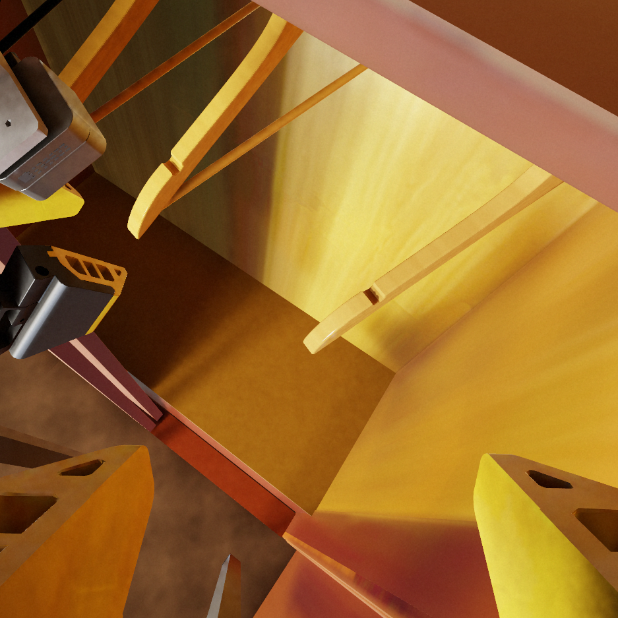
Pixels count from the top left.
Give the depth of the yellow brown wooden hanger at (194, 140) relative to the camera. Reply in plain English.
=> 15.4 in, roughly.
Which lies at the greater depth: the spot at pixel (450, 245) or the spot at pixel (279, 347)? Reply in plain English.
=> The spot at pixel (279, 347), I'd say.
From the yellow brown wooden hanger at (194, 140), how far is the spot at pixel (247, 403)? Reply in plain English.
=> I get 43.0 in.
